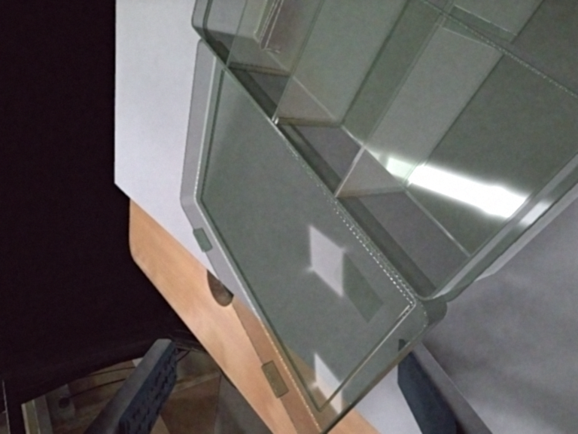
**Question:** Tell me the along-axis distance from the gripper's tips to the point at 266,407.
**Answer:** 127 mm

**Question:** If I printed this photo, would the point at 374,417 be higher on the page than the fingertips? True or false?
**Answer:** false

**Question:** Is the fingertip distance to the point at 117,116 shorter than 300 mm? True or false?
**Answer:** false

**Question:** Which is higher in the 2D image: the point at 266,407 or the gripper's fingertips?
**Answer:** the gripper's fingertips

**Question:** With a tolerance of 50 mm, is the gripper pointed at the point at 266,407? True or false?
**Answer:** false

